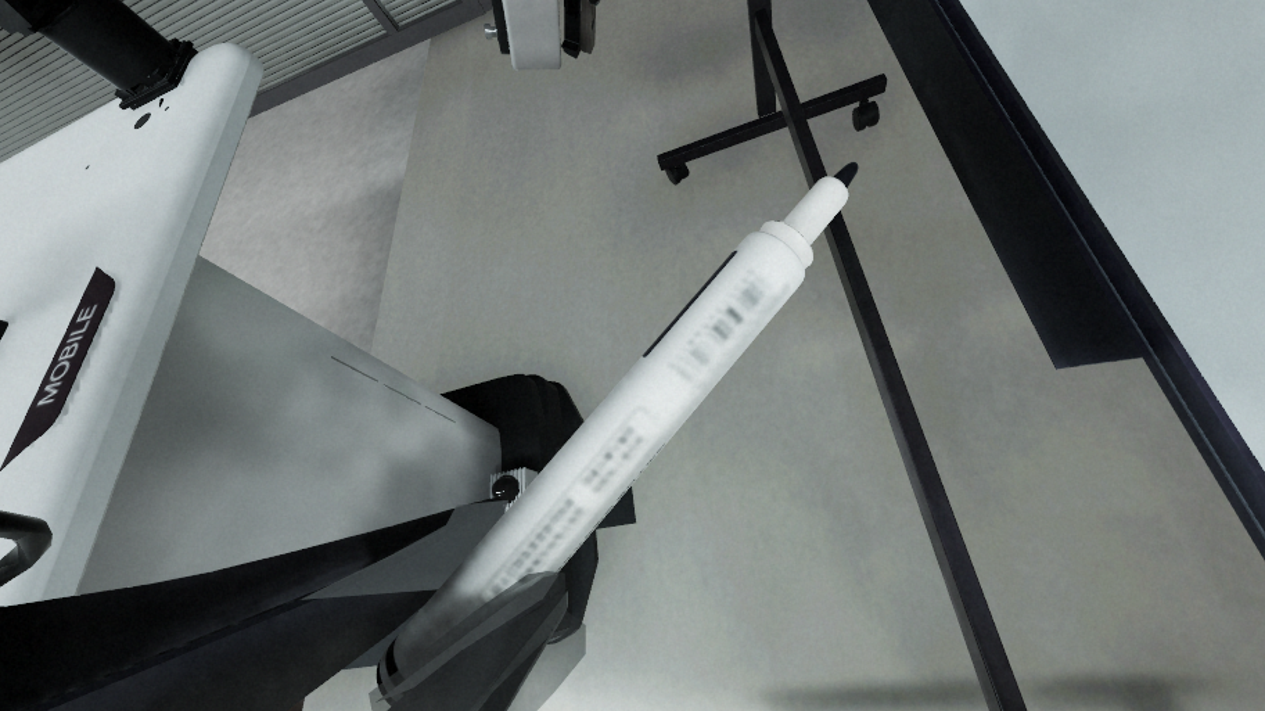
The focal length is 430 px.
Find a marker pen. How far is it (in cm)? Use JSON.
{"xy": [534, 546], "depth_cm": 7.8}
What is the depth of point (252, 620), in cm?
6.2
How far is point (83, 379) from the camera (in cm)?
25.9
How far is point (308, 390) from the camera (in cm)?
51.9
